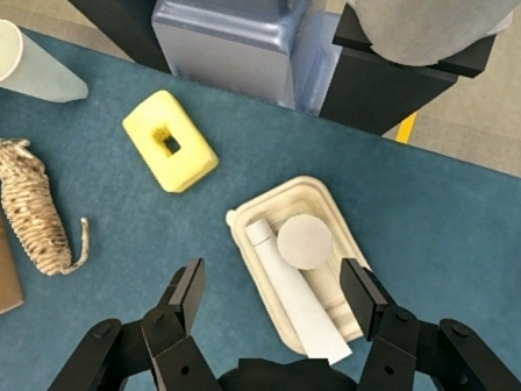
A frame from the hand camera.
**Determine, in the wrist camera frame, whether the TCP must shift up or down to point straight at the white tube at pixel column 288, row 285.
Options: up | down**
down

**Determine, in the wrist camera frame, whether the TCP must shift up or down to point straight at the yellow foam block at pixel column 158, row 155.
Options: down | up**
up

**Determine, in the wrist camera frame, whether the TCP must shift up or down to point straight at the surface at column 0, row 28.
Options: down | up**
up

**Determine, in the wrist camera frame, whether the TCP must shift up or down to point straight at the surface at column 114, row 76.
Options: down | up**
up

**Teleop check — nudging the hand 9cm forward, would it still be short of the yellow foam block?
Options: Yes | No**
Yes

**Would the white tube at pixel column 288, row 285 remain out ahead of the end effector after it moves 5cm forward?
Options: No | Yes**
Yes

